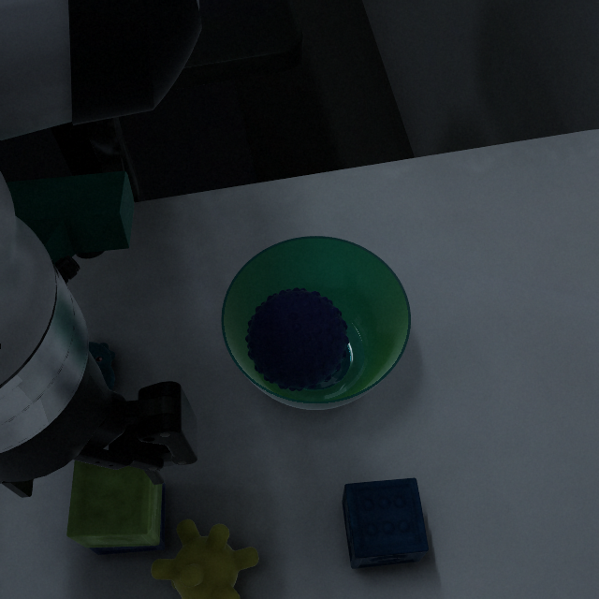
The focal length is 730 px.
[request] What's the distance between the purple ball at <293, 332> and the blue block at <381, 520> (millimetres)?
[reply] Looks like 157 mm.
[request] I'd like to know which is nearer the camera: the spot at pixel <7, 398> or the yellow microbe shaped toy at <216, 571>.
[reply] The spot at pixel <7, 398> is the nearer one.
[request] What's the depth to the purple ball at <293, 332> (millimetres)?
[reply] Close to 581 mm.
